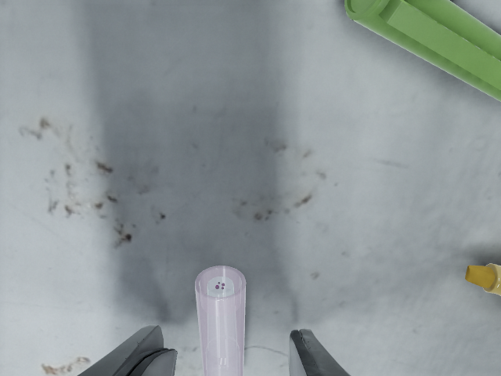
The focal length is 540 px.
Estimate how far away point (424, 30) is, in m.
0.099
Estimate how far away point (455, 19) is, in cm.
10.2
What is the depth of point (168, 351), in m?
0.137
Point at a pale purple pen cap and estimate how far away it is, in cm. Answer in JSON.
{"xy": [223, 302], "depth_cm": 13.3}
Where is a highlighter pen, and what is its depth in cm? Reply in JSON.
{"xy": [482, 276], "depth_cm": 13.5}
